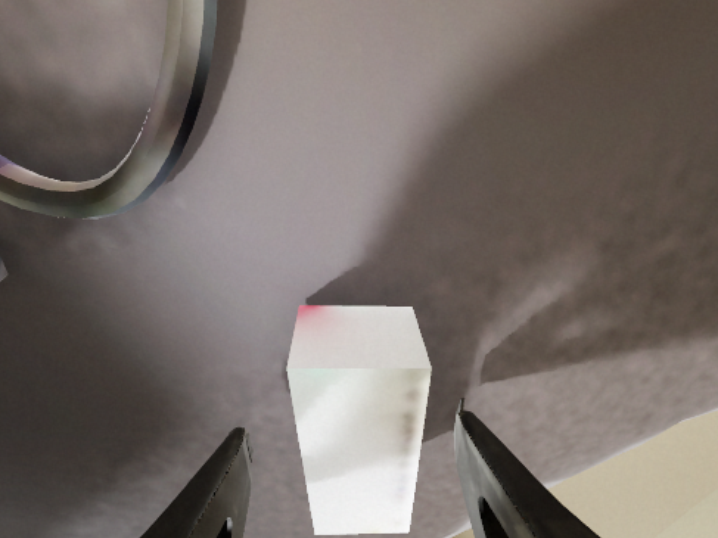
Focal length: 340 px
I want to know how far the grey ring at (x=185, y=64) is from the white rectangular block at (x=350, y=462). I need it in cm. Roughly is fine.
About 9 cm.
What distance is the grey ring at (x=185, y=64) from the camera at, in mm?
58 mm from the camera.
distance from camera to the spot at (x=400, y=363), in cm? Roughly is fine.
Looks like 7 cm.
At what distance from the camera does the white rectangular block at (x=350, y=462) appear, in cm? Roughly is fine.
9 cm or so.
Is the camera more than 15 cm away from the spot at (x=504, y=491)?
No.
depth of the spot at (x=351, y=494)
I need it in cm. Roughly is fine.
Roughly 9 cm.
